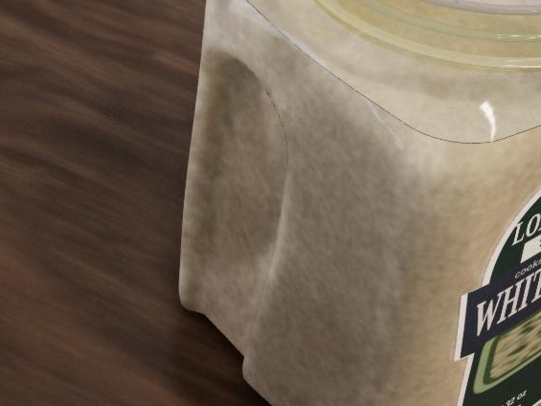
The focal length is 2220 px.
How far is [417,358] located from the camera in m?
0.540

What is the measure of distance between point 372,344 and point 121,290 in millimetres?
106

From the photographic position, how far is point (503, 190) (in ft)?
1.664

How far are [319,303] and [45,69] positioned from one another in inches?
6.73

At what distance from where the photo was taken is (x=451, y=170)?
1.634ft

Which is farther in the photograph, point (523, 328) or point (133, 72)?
point (133, 72)

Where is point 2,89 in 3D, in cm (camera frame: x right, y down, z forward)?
(-8.2, -3.5, 67.9)

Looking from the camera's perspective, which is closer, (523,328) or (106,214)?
(523,328)

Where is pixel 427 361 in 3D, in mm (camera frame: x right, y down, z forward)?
(38, 39, 540)

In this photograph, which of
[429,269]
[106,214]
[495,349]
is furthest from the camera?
[106,214]

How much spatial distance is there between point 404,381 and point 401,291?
31mm

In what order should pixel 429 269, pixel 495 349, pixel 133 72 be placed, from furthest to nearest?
pixel 133 72, pixel 495 349, pixel 429 269

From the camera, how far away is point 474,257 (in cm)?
51.9

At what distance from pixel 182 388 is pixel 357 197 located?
0.105m

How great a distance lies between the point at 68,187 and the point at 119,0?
0.088 metres

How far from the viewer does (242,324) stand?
1.953ft

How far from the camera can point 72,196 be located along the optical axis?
64.9 cm

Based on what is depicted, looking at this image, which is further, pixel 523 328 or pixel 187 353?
pixel 187 353

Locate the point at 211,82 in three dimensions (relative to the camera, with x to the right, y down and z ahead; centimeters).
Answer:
(-1.5, -3.0, 56.3)

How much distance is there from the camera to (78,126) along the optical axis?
670 millimetres

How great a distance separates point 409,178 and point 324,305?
61 mm

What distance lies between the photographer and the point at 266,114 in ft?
1.815

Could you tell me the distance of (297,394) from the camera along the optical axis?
1.898 ft
